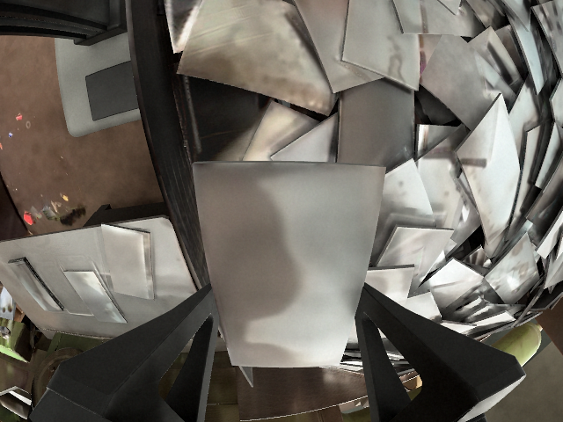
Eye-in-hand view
1. How much distance separates the camera from the flat metal plate at <325, 32>? Roughly is fine.
12 cm
2. I need to know: is the spot at <303, 238> nearer the camera than the spot at <91, 178> is?
Yes
3. Which is at less depth: the spot at <378, 96> or the loose metal plate at <292, 248>?
The loose metal plate at <292, 248>
4. Calculate the distance from the spot at <196, 137> to the loose metal plate at <292, 248>. Roughly is fine.
10 cm
5. Measure the flat metal plate at <325, 32> to the spot at <303, 238>, straight line. Roughly is fine.
12 cm
6. Distance of the spot at <147, 207> from the lens? Roughly is fine.
85 cm
7. Give me the depth of the spot at <196, 137>. Roughly is fine.
14 cm
8. please estimate depth for the spot at <530, 102>
Roughly is fine.
11 cm
